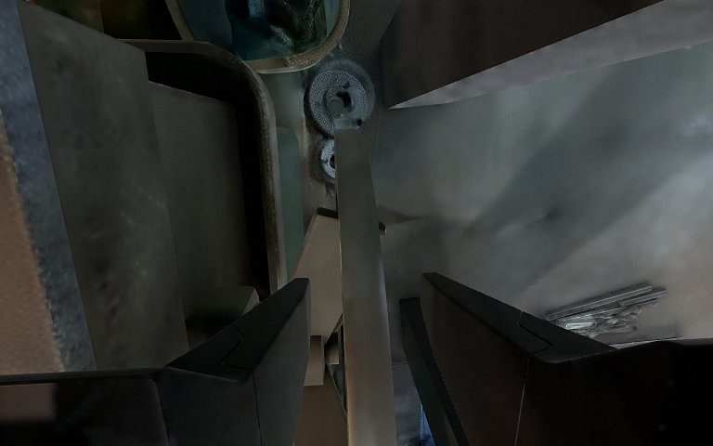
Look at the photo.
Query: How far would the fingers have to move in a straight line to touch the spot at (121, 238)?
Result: Estimated at 8.9 centimetres.
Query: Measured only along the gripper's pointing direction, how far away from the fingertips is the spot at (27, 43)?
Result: Something like 1.0 centimetres.
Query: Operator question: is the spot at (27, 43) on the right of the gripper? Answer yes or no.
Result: No.
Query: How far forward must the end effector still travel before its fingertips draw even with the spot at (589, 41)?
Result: The spot at (589, 41): 12.0 centimetres.
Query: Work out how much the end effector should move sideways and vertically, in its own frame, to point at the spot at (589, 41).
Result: The sideways and vertical offset from the gripper's axis to the spot at (589, 41) is 13.3 centimetres to the right and 8.5 centimetres up.
